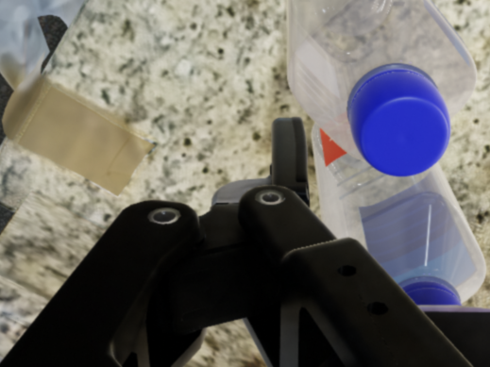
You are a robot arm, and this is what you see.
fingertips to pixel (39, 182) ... 30.6 cm
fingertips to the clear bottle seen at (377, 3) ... 7.8 cm
